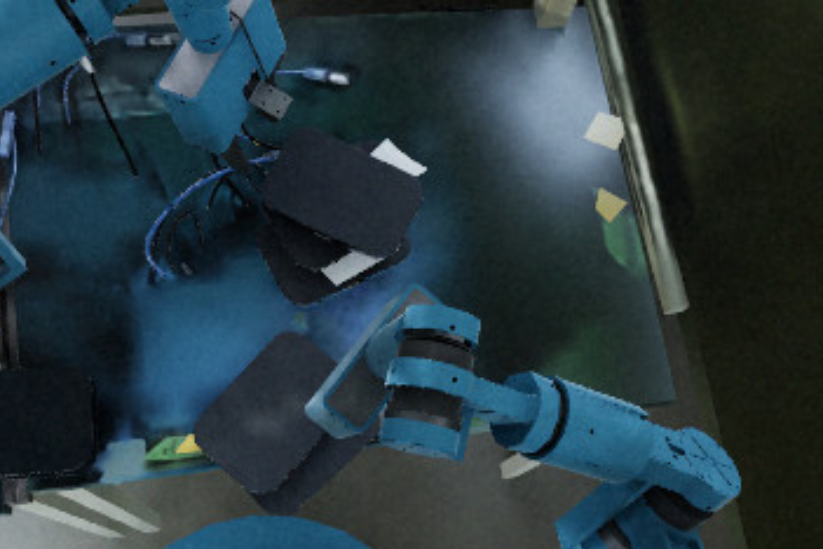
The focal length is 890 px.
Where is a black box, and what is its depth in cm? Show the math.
Pixel: (331, 172)
Endpoints: (274, 162), (408, 224)
Apparent size = sqrt((408 - 274)^2 + (224 - 162)^2) = 148 px
Physical size: about 16.3 cm
Depth = focal length * physical size / apparent size = 890 * 16.3 / 148 = 98.0 cm
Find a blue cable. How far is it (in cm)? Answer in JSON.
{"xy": [8, 120], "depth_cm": 102.5}
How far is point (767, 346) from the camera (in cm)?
116.3
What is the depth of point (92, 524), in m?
1.413
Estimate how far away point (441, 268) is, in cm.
108.2
